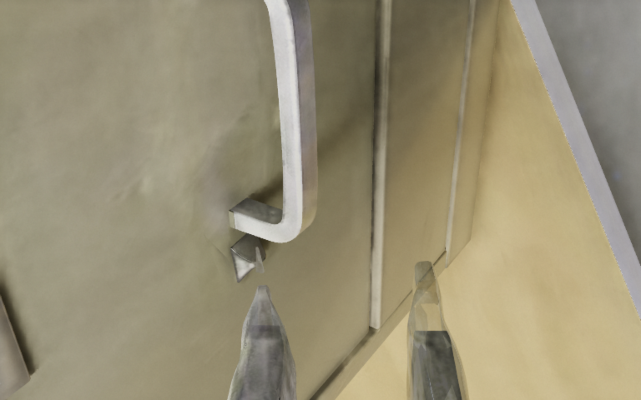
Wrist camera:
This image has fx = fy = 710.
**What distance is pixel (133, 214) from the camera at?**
Around 204 mm.

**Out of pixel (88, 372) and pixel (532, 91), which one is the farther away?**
Pixel (532, 91).

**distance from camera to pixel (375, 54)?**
Around 297 mm.

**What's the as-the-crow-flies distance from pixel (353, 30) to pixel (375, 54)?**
Around 24 mm.

